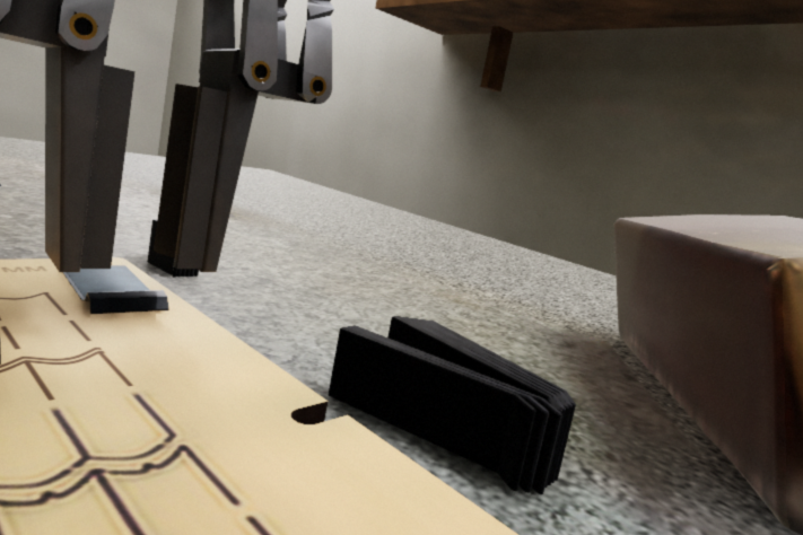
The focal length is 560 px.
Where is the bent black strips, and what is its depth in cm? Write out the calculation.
Location: (387, 386)
Edges: (336, 350), (527, 448)
Span in pixels = sqrt((527 - 336)^2 + (448 - 350)^2) = 215 px
Real span ≈ 6.7 cm
Distance = focal length * real span / span in pixels = 560 * 6.7 / 215 = 17.5 cm
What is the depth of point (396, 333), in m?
0.207
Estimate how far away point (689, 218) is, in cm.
30.0
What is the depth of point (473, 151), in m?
1.308
